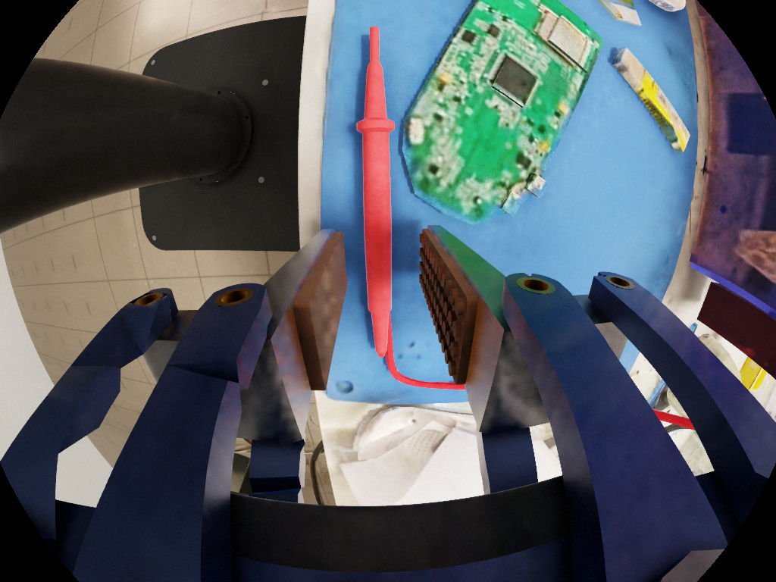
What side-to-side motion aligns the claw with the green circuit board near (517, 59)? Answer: 5.1 centimetres to the right to line up with the green circuit board near (517, 59).
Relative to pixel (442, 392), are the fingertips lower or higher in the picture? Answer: In the picture, the fingertips appear higher than pixel (442, 392).
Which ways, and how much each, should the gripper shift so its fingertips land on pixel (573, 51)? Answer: 7.6 centimetres to the right, 8.8 centimetres up and 0.9 centimetres forward to get there.
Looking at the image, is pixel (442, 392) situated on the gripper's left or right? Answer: My answer: right.
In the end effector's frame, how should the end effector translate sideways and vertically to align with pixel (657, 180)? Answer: In the tool frame, pointing the fingers straight at pixel (657, 180) calls for a shift of 14.1 centimetres to the right and 4.2 centimetres up.
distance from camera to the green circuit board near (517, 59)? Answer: Around 7.7 centimetres.
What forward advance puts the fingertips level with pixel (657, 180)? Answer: About 1.3 centimetres.
